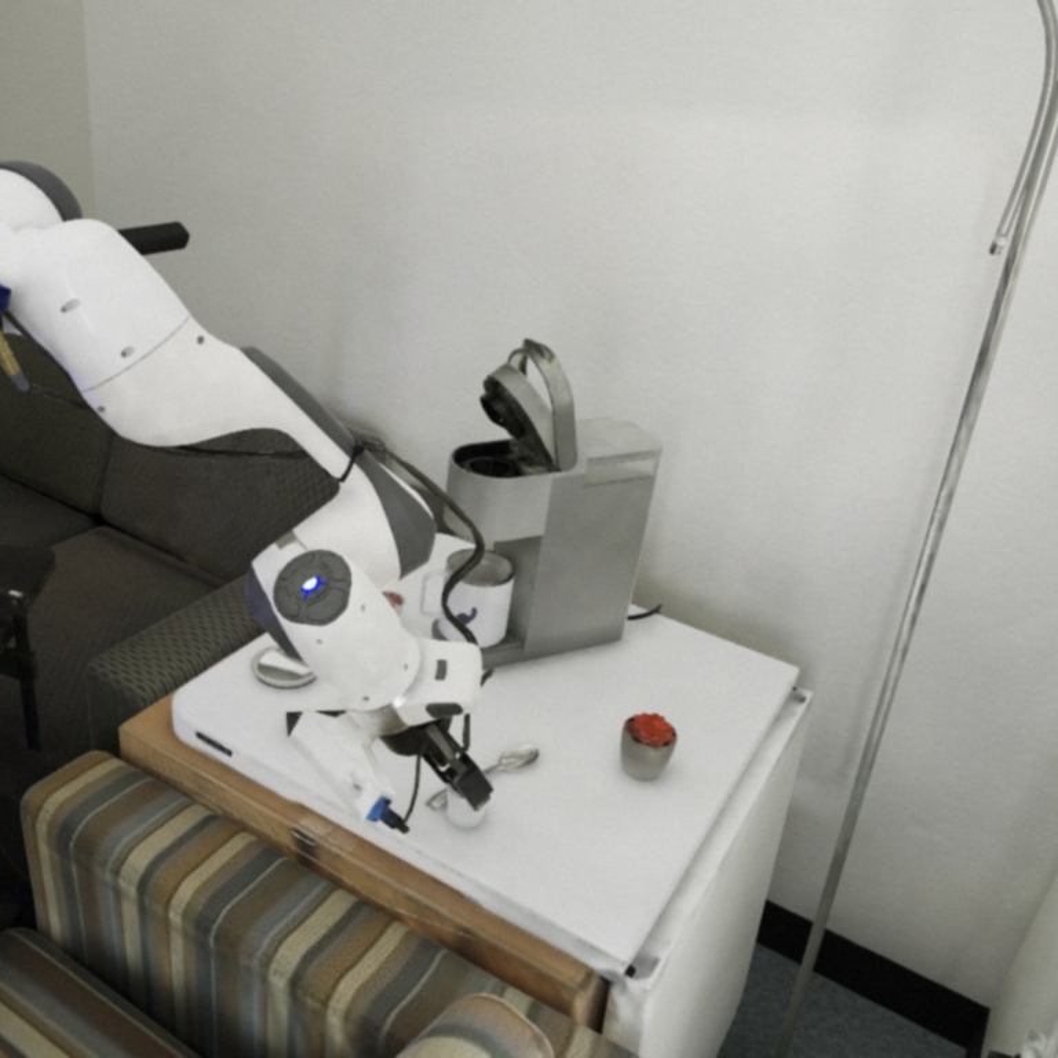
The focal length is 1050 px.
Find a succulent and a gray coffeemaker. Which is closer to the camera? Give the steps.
Succulent: pixel (655, 745), depth ≈ 116.0 cm
Gray coffeemaker: pixel (576, 550), depth ≈ 131.8 cm
Comparison: 116.0 < 131.8
Closer: succulent
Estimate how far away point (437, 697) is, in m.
0.91
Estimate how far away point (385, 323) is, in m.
1.85
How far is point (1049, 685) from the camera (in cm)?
144.1
